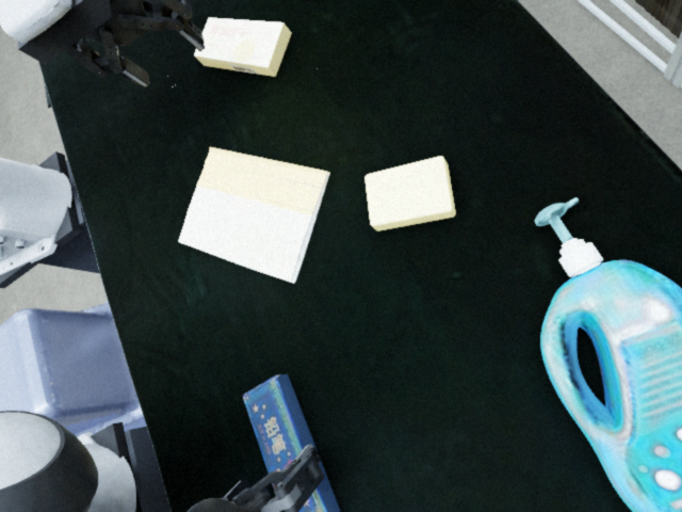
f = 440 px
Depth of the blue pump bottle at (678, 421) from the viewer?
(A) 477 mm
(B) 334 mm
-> (B) 334 mm
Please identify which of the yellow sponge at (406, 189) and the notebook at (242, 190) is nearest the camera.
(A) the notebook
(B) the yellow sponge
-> (B) the yellow sponge
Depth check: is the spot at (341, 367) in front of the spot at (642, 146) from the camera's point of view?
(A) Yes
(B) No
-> (B) No
